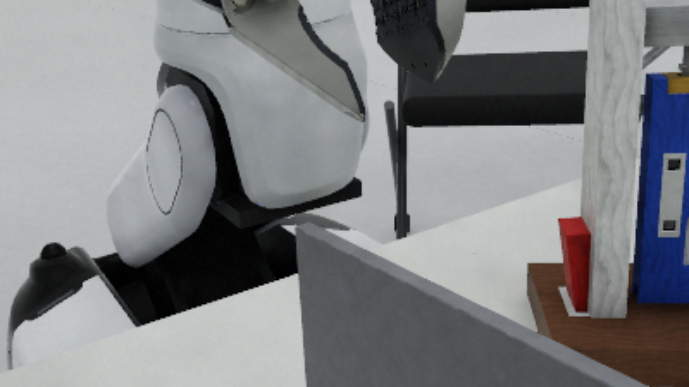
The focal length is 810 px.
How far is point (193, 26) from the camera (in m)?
0.847
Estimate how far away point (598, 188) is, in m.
0.464
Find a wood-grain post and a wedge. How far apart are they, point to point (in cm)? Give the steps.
Wood-grain post: pixel (612, 98), depth ≈ 44.7 cm
Wedge: pixel (574, 246), depth ≈ 48.5 cm
Offset in the image plane ≈ 8.6 cm
Depth offset = 48.5 − 44.7 = 3.8 cm
Total distance = √(offset in the image plane² + depth offset²) = √(8.6² + 3.8²) = 9.4 cm
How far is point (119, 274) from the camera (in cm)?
147.3
